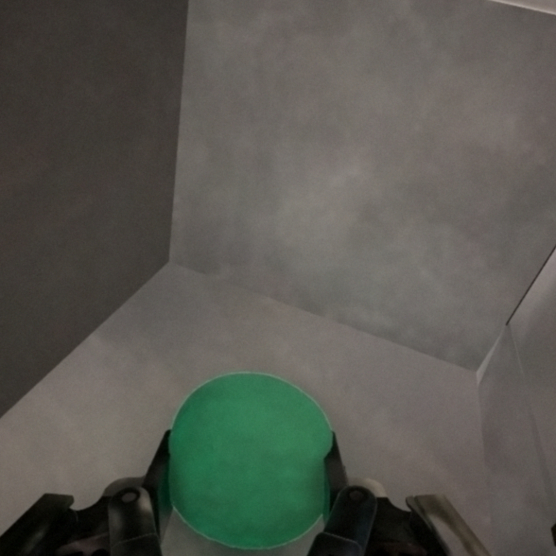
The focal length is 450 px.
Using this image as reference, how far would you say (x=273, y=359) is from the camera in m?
0.283

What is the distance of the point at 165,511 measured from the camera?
0.512ft

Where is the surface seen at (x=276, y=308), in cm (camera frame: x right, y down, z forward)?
(-0.1, 2.2, 32.6)

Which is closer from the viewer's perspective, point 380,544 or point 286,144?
point 380,544

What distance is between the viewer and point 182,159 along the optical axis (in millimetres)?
299

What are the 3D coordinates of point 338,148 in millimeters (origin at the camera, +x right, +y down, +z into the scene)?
(36, -77, 264)

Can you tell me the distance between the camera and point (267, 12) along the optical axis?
0.239 m

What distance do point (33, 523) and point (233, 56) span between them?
24.0cm

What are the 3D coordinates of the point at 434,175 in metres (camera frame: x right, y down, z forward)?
(0.089, -0.059, 0.255)

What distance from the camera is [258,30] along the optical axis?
24.5cm

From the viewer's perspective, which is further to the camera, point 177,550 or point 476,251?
point 476,251

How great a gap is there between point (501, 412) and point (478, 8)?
0.209 meters

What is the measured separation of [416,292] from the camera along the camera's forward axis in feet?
0.971

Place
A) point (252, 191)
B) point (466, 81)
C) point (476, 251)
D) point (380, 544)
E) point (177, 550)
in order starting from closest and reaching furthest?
point (380, 544), point (177, 550), point (466, 81), point (476, 251), point (252, 191)

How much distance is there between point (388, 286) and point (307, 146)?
0.349 ft

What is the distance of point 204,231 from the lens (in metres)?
0.322

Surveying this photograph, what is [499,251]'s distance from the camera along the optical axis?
26.6cm

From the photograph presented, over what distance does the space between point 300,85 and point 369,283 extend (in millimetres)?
133

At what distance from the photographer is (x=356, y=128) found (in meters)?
0.255

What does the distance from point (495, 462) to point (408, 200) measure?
0.495ft

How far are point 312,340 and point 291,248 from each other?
65 mm

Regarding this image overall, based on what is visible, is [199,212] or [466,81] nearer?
[466,81]

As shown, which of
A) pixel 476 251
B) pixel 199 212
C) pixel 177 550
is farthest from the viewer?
pixel 199 212
